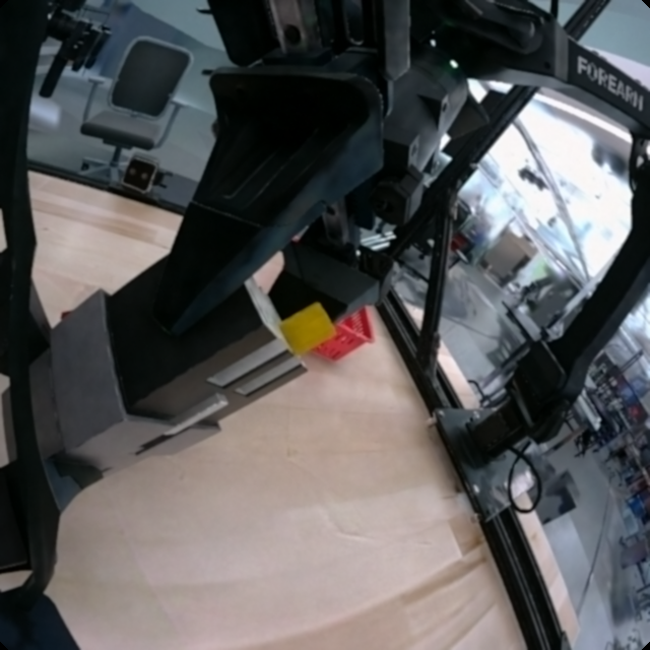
The yellow block at pixel 305,322 is how far from the camera? Answer in inches. No need to be exact.
4 inches
The spot at pixel 402,177 is how far from the camera? Answer in inches. No need to be exact.
4 inches
The spot at pixel 123,445 is how far from the camera? Answer in inches. No need to be exact.
3 inches
The spot at pixel 233,378 is how far from the camera? Answer in inches. No need to be exact.
4 inches
